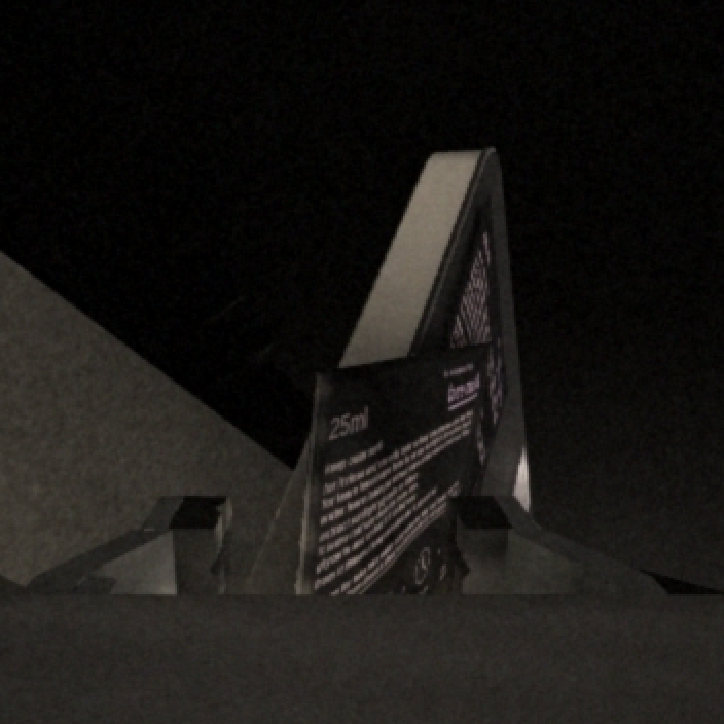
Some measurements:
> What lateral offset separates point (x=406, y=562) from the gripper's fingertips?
2.3 cm to the right
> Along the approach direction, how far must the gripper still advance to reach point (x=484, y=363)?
approx. 10.8 cm
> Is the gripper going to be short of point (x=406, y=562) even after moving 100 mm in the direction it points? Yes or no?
no
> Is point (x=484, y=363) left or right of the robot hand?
right
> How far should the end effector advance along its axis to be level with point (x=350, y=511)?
approx. 0.8 cm
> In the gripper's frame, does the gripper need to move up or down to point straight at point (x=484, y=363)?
up
